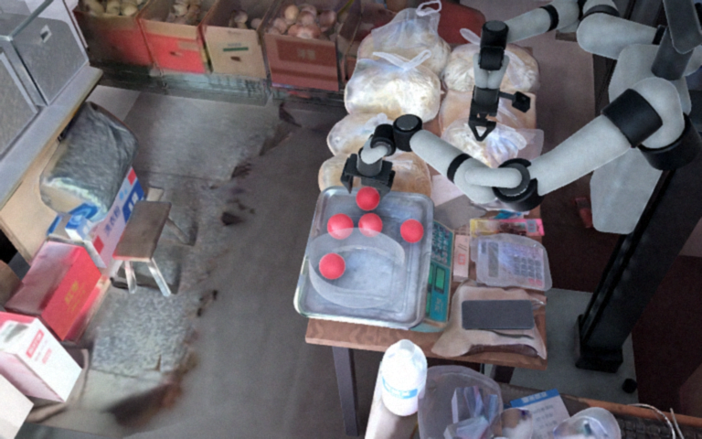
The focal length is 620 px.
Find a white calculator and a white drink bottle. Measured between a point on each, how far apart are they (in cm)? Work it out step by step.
White calculator: pixel (498, 261), depth ~ 153.4 cm
White drink bottle: pixel (413, 370), depth ~ 110.8 cm
Offset across the image ~ 30.3 cm
Depth offset = 153.4 - 110.8 = 42.6 cm
Total distance = sqrt(offset across the image**2 + depth offset**2) = sqrt(30.3**2 + 42.6**2) = 52.3 cm
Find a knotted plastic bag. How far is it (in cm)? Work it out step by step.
Pixel: (419, 91)
Edges: (345, 85), (440, 85)
Size in the image = 440 - 345 = 95 px
Real size ~ 28.8 cm
Distance from the camera = focal length * real size / size in the image = 620 * 28.8 / 95 = 188.0 cm
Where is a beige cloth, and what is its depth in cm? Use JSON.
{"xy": [514, 342], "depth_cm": 137.3}
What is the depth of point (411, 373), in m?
1.109
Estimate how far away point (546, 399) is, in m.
1.245
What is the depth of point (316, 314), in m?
1.359
